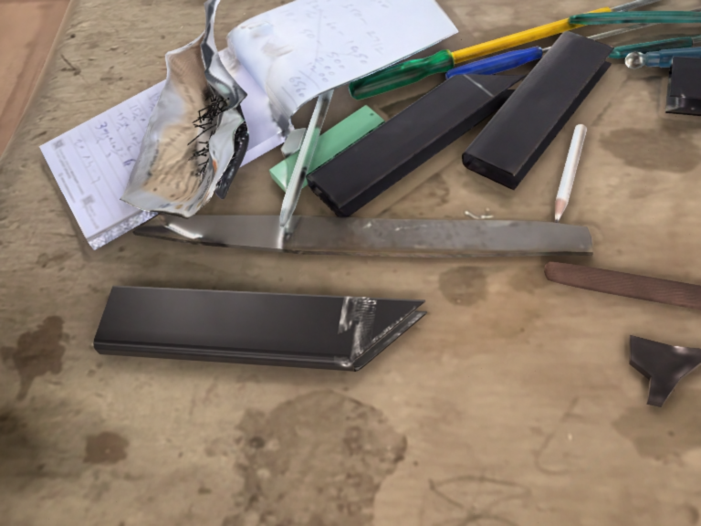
Give an estimate of the distance between the crumpled torn packet @ column 204, row 92 and the yellow handled screwdriver @ column 399, row 74. Measure in mm. Digits only.

138

Need the camera-distance difference: the yellow handled screwdriver @ column 399, row 74 minus the black metal bar @ column 326, row 333. Measure in mm. Digits only.

105

What depth does the camera see the flat grey metal strip @ column 207, row 226 at? Measure in mm. Digits only.

503

What is the distance between the camera and pixel column 367, row 173? Measure in mm. Digits only.

494

camera to the crumpled torn packet @ column 204, row 92 distance pls
Measure in mm. Digits only.

537

